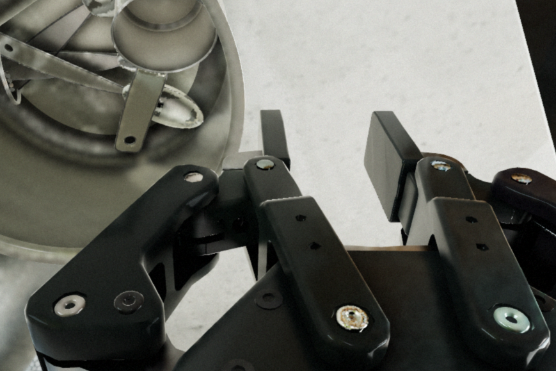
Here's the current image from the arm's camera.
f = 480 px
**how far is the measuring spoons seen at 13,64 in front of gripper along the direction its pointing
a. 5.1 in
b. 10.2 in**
a. 5.1 in

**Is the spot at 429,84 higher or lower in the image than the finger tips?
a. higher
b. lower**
a. higher

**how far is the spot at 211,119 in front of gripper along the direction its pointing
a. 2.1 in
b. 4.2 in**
b. 4.2 in

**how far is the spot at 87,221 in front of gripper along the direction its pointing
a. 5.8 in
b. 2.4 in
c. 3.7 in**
b. 2.4 in

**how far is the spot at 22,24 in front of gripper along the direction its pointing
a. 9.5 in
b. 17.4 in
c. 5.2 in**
c. 5.2 in

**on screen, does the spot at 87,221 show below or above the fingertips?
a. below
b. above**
a. below

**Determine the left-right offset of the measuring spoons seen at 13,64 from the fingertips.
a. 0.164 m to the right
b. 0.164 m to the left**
b. 0.164 m to the left

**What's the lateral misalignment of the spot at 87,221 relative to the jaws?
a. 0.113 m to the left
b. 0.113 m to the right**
a. 0.113 m to the left

